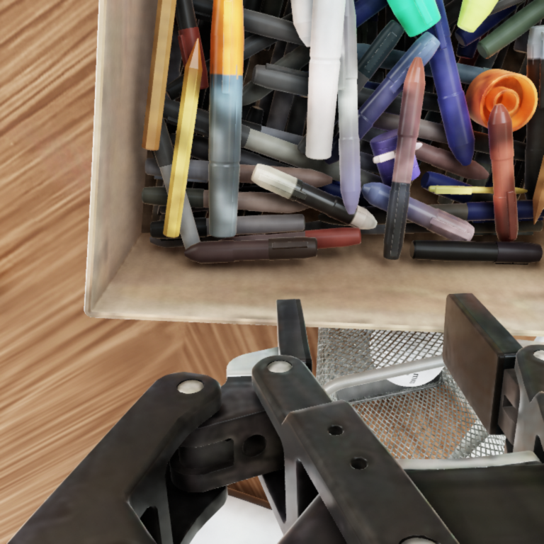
the grey orange highlighter at (224, 68) observed depth ... 24.6 cm.
spatial distance the marker at (321, 57) to the grey mesh basket at (358, 381) ... 13.1 cm.
depth reading for the grey pen at (346, 136) ... 25.8 cm.
the marker at (321, 57) distance to camera ... 24.3 cm.
point (300, 318) or the grey mesh basket at (358, 381) farther away ... The grey mesh basket at (358, 381).
the grey orange highlighter at (224, 68)–point (184, 513) distance ... 18.3 cm.
point (103, 329) camera depth ... 35.0 cm.
